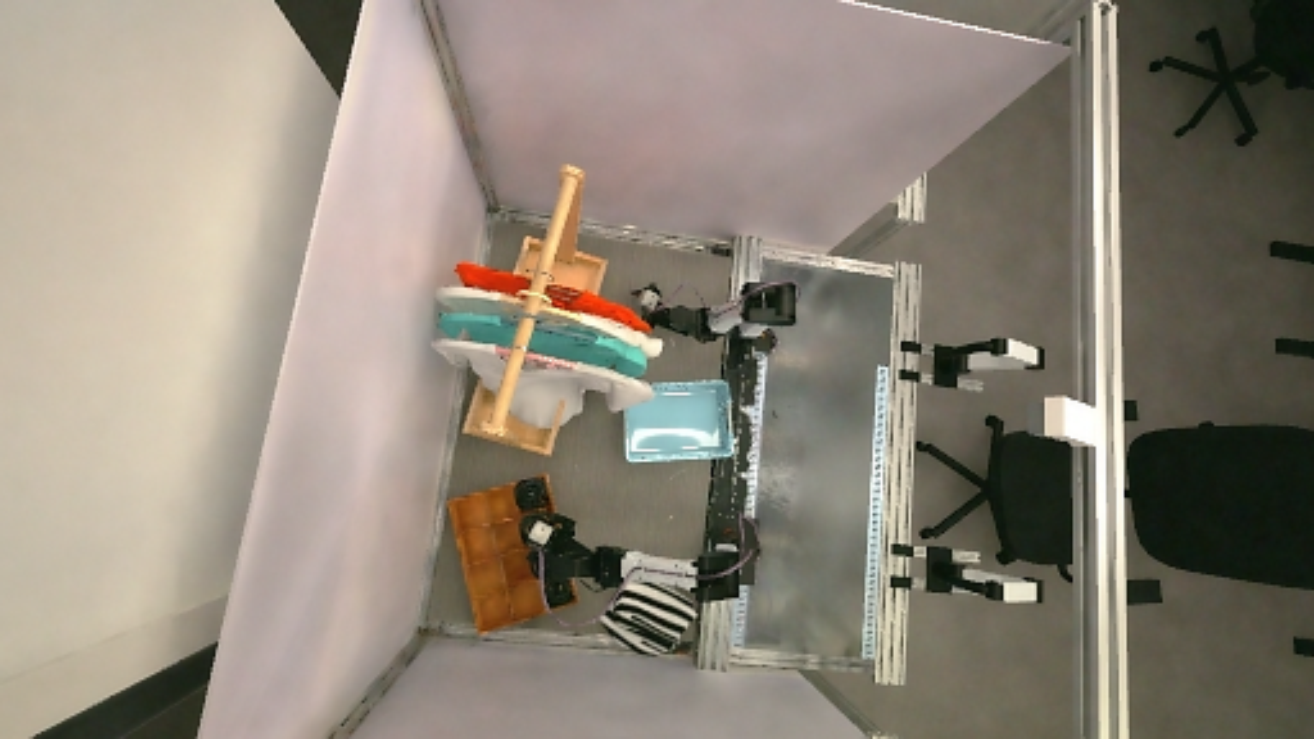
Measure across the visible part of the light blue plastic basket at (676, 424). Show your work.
Physical size ≈ 30.2 cm
Opposite edges: (623, 423), (730, 419)
Apparent size = √((730 - 623)² + (423 - 419)²) = 107 px
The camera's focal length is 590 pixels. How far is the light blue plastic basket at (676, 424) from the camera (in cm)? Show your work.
Depth = focal length × physical size / apparent size = 590 × 30.2 / 107 = 166.5 cm
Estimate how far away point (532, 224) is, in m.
1.752
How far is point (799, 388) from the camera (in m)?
1.766
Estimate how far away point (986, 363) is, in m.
1.689
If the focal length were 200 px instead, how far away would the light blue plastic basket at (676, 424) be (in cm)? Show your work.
Depth = focal length × physical size / apparent size = 200 × 30.2 / 107 = 56.4 cm
